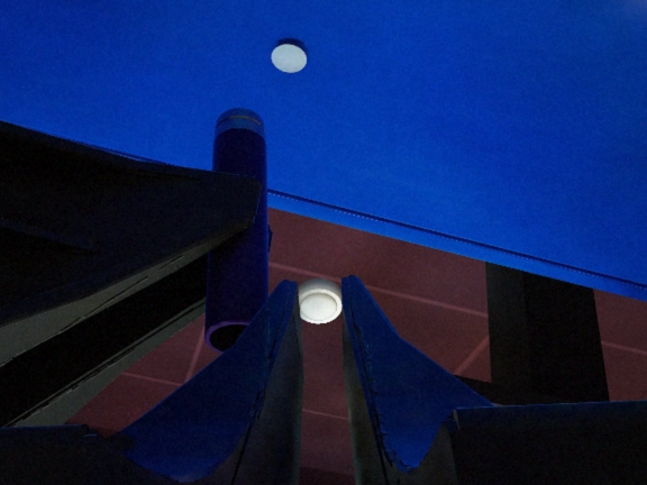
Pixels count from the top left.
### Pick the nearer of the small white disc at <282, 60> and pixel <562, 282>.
the small white disc at <282, 60>

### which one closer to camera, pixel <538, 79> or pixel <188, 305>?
pixel <188, 305>

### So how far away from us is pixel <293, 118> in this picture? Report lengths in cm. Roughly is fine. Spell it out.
thirty centimetres

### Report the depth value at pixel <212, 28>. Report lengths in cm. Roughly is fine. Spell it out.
twenty-seven centimetres

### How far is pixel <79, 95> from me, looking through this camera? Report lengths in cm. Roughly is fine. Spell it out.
thirty centimetres

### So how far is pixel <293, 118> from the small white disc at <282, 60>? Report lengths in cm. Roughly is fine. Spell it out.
three centimetres

